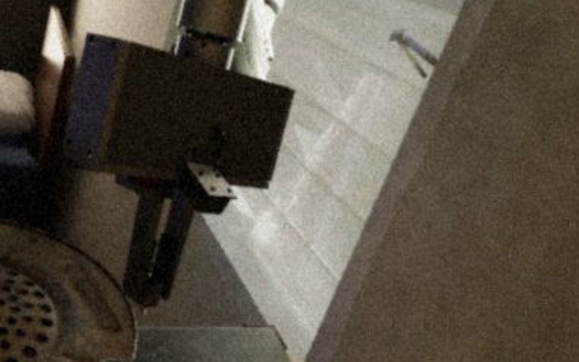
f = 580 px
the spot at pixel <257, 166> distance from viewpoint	17.8 in
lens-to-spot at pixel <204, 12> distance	15.1 in
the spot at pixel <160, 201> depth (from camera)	15.9 in
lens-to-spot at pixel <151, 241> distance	16.0 in
